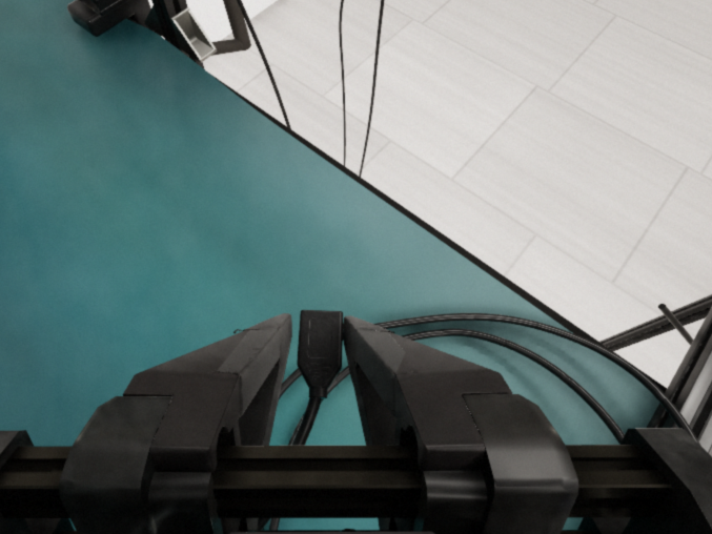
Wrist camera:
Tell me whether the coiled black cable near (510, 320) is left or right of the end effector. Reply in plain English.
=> To center on the coiled black cable near (510, 320), the arm must translate right.
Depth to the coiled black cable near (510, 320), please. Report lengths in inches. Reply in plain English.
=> The z-distance from the camera to the coiled black cable near (510, 320) is 9.7 inches.
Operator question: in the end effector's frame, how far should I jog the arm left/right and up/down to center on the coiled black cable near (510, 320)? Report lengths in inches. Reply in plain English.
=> To line the gripper up with the coiled black cable near (510, 320) in its own frame, it should move 4.5 inches to the right and 1.7 inches down.
